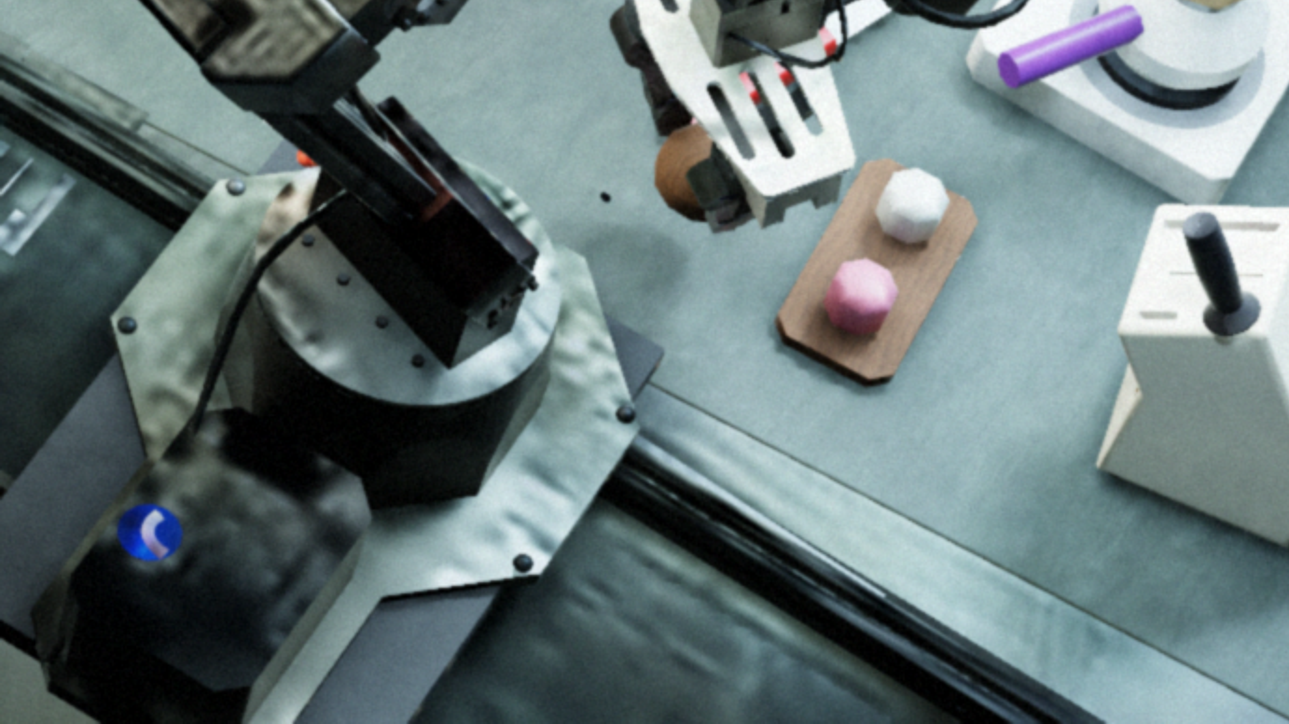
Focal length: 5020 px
Looking through the camera, the white slotted block at (1269, 458) is about 2.09 m away.
In camera coordinates, the pink toy food at (860, 284) has a depth of 2.13 m.
In reality, the pink toy food at (860, 284) is 0.03 m wide.
For the white toy food at (914, 222), the width is 0.03 m.
